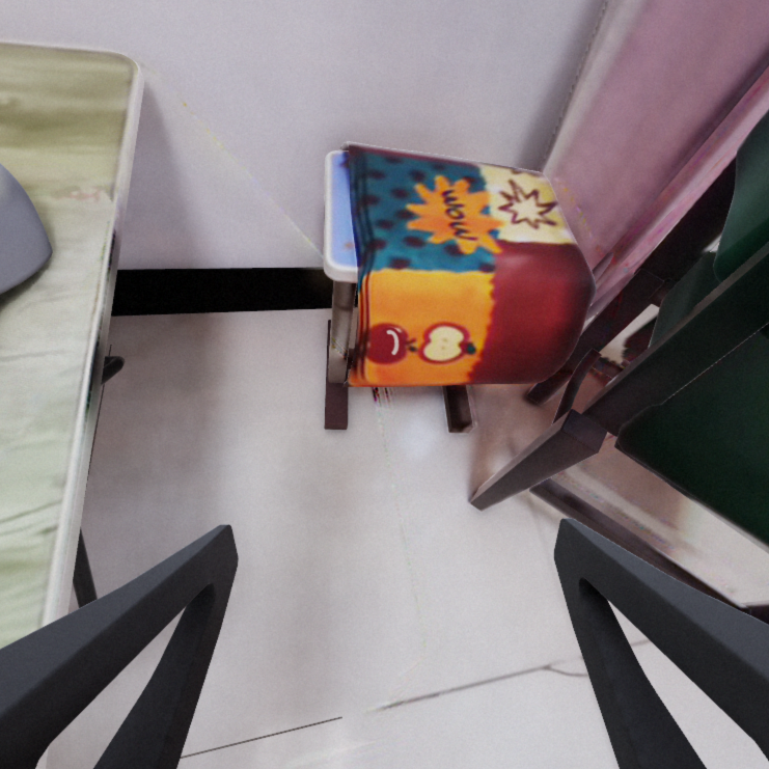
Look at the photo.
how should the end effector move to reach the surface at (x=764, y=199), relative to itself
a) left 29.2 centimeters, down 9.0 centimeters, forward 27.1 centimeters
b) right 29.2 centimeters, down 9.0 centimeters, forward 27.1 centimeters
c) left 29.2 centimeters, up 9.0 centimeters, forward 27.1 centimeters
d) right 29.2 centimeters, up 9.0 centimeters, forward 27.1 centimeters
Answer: d) right 29.2 centimeters, up 9.0 centimeters, forward 27.1 centimeters
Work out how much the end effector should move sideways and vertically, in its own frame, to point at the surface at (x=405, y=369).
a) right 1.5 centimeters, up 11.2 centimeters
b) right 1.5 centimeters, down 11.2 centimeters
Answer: b) right 1.5 centimeters, down 11.2 centimeters
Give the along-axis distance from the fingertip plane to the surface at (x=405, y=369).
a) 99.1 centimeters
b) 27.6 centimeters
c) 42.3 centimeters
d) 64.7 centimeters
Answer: c) 42.3 centimeters
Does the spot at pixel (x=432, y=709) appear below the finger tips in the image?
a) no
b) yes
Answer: b) yes
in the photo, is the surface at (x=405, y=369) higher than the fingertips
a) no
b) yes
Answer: b) yes
